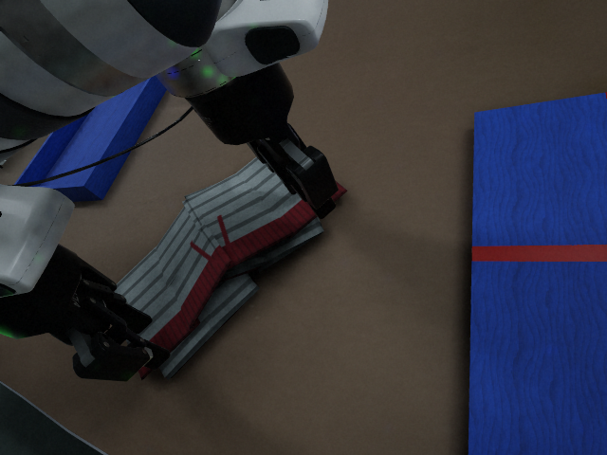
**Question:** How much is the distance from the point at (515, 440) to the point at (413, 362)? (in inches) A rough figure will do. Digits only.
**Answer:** 4

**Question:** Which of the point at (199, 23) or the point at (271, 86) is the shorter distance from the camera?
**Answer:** point at (199, 23)

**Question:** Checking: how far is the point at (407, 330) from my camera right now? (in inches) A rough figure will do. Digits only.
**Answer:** 14

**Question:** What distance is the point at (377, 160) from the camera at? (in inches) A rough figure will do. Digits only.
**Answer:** 18

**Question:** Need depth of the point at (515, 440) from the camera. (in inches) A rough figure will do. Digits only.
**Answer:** 10

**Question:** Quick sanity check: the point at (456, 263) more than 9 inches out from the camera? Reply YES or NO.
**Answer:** YES

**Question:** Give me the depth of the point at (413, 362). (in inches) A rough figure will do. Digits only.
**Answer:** 13

